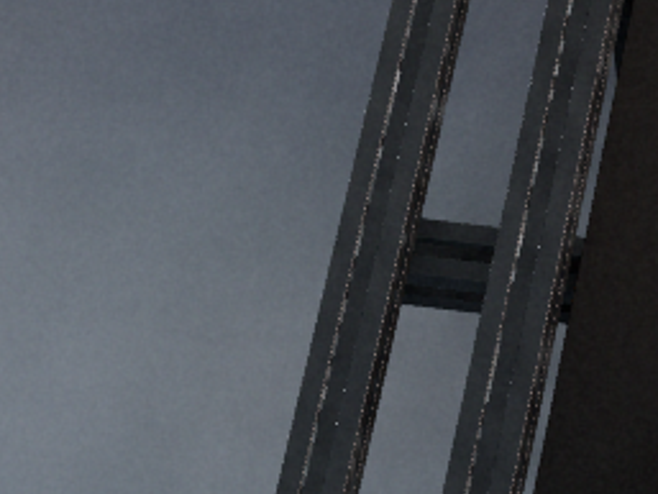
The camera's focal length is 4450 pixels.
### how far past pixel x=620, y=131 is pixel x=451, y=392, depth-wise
77 cm

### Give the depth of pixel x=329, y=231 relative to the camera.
288 cm

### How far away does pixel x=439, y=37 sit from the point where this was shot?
205 cm

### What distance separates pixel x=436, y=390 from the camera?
281 cm

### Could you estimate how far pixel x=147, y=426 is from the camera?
282 cm

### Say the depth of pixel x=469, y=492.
193 cm

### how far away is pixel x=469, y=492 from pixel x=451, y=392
88 cm

